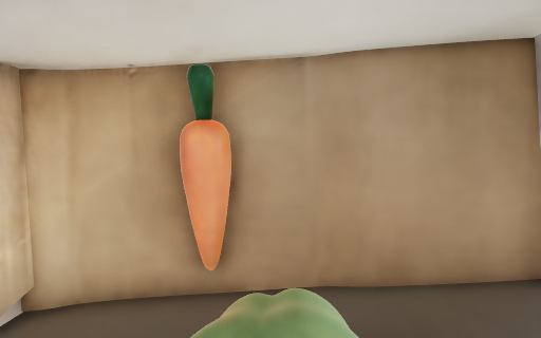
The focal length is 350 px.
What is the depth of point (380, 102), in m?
0.215
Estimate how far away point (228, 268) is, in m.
0.223
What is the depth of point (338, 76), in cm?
21.8
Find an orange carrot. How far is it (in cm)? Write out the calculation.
Pixel: (213, 154)
Endpoints: (205, 64), (205, 265)
Apparent span = 265 - 64 = 201 px
Physical span ≈ 11.7 cm
Distance from the camera = focal length · physical span / apparent span = 350 · 11.7 / 201 = 20.4 cm
